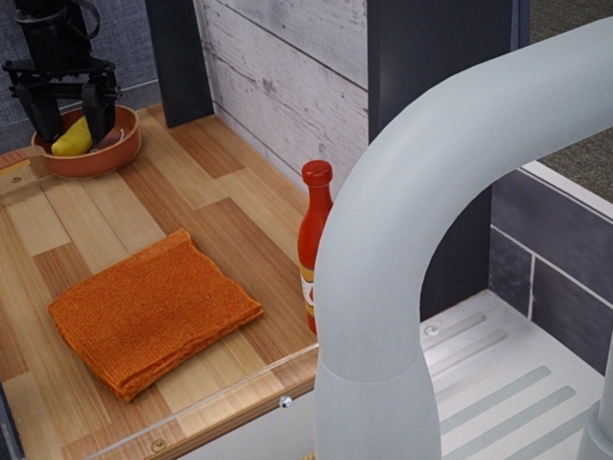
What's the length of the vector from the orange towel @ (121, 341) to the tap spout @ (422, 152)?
~0.336 m
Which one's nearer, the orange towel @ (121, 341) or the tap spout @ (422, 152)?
the tap spout
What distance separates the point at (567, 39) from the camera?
~0.182 m
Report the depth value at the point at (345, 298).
~0.175 m
